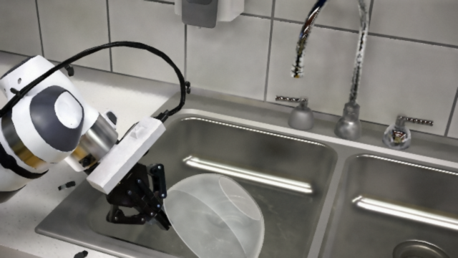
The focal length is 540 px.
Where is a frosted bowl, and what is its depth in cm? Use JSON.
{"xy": [223, 227], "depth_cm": 85.0}
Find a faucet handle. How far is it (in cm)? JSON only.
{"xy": [303, 105], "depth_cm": 113.1}
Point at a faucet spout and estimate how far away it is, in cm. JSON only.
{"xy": [363, 41], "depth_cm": 103.5}
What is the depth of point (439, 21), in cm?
105.3
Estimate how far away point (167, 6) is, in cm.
123.1
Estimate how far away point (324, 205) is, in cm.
92.8
